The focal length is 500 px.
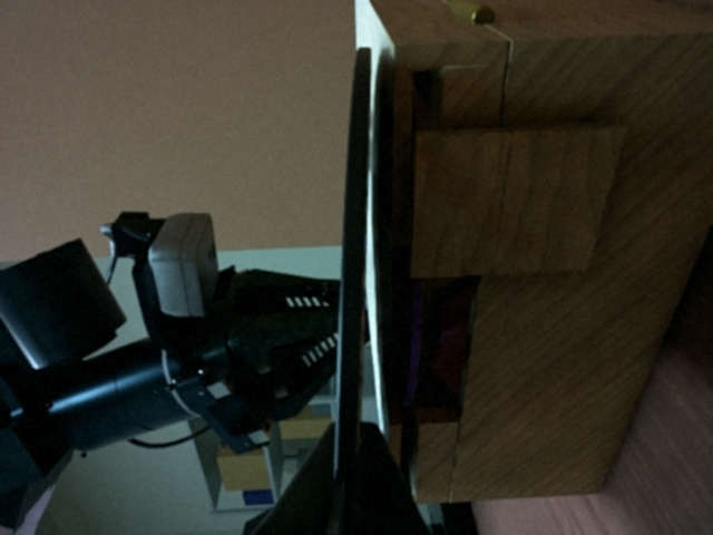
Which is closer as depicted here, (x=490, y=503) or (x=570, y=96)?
(x=570, y=96)

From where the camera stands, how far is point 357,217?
2.72 inches

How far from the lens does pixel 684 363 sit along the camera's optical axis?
13.0 cm

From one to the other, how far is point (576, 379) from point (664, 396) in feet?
0.076

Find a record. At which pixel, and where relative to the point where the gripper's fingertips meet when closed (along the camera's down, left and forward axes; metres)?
(358, 110), offset (-0.059, -0.001, -0.015)

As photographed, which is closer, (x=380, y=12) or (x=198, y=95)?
(x=380, y=12)

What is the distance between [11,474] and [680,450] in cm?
33.0

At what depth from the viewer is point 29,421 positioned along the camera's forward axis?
11.43 inches

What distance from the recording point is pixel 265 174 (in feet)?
2.580

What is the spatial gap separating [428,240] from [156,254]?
0.157 m

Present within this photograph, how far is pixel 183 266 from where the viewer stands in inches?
8.96

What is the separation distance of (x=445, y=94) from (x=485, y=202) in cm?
2.4

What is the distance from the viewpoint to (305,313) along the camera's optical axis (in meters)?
0.268

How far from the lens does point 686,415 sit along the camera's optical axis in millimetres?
130

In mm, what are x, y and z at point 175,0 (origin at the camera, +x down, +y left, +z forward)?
(-357, 242, 664)

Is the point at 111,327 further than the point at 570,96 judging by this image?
Yes

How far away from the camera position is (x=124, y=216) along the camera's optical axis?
27.1cm

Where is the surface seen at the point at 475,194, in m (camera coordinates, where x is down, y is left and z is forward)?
(-0.015, -0.025, 0.104)
